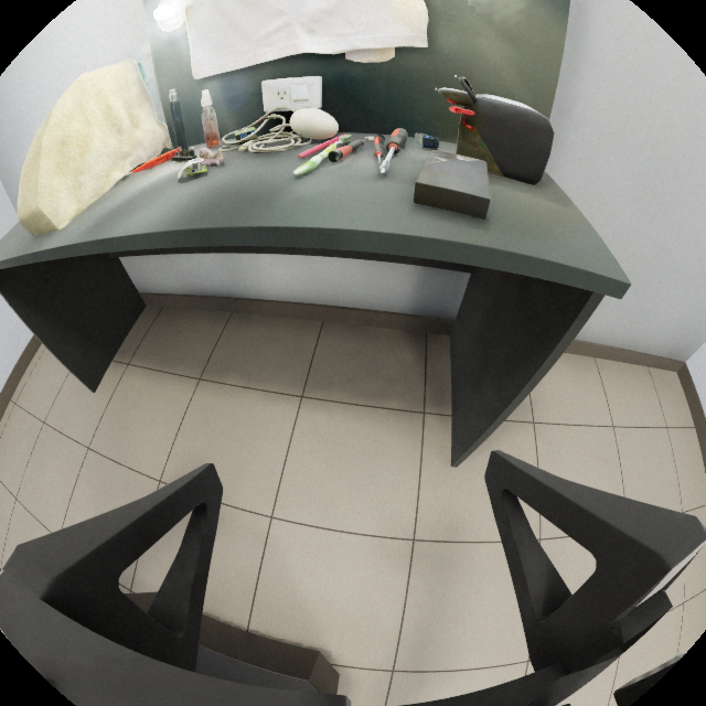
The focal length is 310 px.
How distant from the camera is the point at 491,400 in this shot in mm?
616

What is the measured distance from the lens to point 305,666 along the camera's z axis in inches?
15.95

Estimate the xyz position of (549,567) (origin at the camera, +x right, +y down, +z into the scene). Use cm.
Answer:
(6.2, 6.8, 6.7)

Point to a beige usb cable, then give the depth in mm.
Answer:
[239,148], 452 mm

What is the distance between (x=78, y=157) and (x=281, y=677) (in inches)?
42.92

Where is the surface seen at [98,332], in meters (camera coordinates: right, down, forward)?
(-1.069, -0.086, 0.991)

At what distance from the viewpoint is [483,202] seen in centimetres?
27.2

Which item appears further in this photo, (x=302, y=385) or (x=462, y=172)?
(x=302, y=385)

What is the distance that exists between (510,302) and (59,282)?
141.1 centimetres

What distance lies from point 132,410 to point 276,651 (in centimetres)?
94.5

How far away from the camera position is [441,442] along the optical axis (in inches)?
35.40

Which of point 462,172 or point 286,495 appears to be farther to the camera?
point 286,495

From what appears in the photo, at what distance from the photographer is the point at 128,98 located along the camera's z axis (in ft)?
1.27

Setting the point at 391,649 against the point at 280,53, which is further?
the point at 391,649

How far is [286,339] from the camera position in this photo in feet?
3.75

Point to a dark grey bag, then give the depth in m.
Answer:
(513, 154), 0.345 m

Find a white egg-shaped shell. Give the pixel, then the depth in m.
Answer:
(310, 126), 0.427 m

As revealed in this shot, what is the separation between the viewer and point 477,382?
2.419 ft

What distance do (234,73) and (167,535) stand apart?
1201 millimetres

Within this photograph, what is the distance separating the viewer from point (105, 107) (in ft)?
1.14
